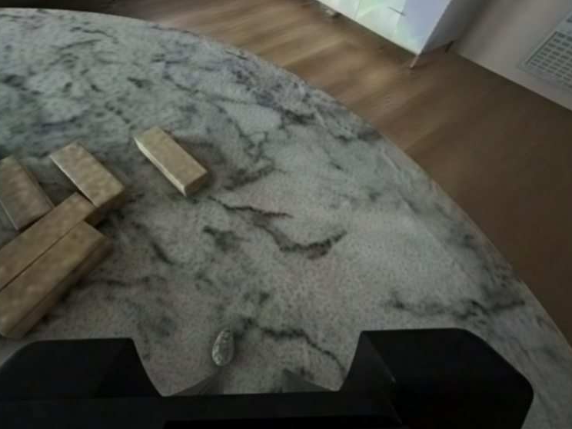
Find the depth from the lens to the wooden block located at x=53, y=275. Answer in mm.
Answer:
Seen from the camera, the wooden block located at x=53, y=275 lies at a depth of 146 millimetres.
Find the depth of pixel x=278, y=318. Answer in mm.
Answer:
Seen from the camera, pixel x=278, y=318 lies at a depth of 176 millimetres.
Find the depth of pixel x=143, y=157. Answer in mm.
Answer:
Seen from the camera, pixel x=143, y=157 lies at a depth of 222 millimetres.
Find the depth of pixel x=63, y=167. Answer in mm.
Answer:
Seen from the camera, pixel x=63, y=167 lies at a depth of 185 millimetres.
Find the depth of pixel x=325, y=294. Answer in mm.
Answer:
Seen from the camera, pixel x=325, y=294 lies at a depth of 191 millimetres.
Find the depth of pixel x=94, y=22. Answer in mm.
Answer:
Seen from the camera, pixel x=94, y=22 lies at a depth of 322 millimetres.
